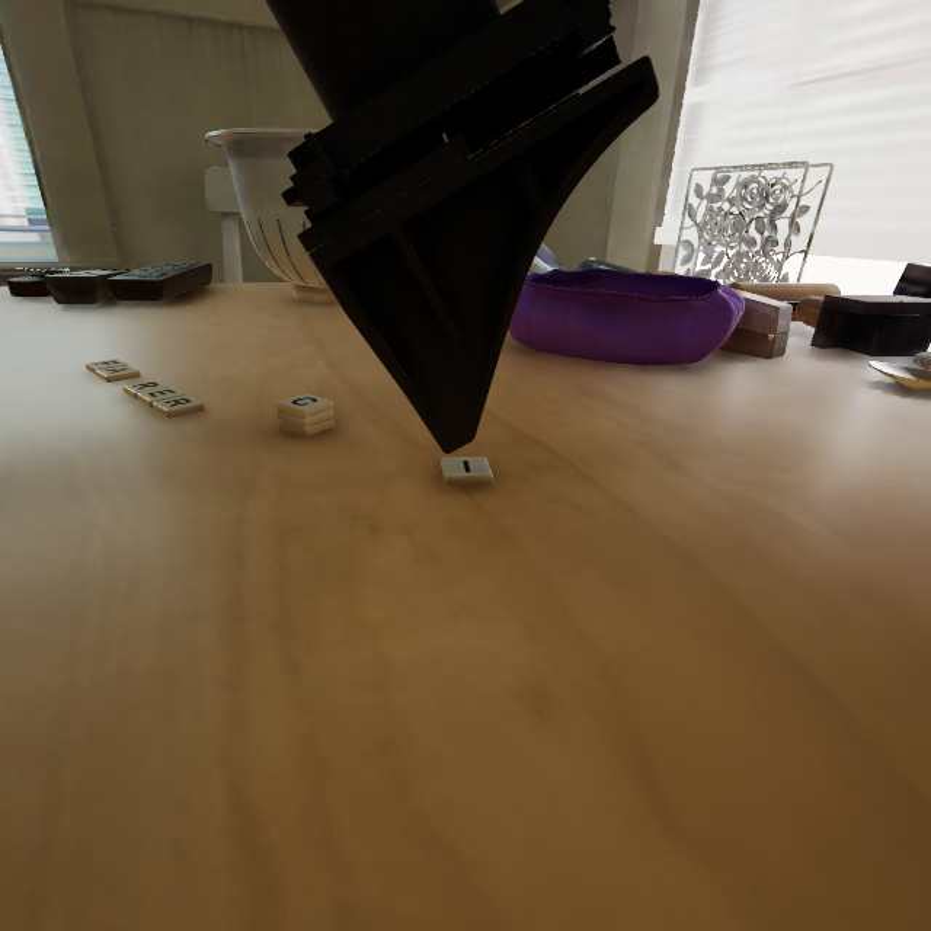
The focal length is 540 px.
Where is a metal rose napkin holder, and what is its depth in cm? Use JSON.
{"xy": [685, 259], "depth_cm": 70.3}
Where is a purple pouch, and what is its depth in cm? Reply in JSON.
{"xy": [650, 326], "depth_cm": 38.6}
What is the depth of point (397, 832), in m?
0.092
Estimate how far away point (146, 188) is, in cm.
121.4
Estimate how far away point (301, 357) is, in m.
0.385
